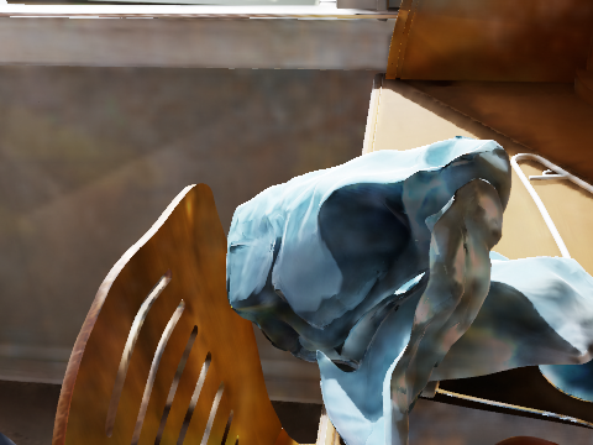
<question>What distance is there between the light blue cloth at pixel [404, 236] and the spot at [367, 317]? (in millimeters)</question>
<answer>~67 mm</answer>
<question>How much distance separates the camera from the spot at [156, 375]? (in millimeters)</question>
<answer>~714 mm</answer>
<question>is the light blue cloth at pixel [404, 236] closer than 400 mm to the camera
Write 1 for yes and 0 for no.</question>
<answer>0</answer>
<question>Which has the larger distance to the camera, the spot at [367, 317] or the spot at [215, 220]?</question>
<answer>The spot at [215, 220]</answer>
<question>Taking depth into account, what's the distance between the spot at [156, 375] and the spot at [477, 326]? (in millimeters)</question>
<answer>~301 mm</answer>
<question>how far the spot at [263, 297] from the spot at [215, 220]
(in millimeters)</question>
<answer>~235 mm</answer>
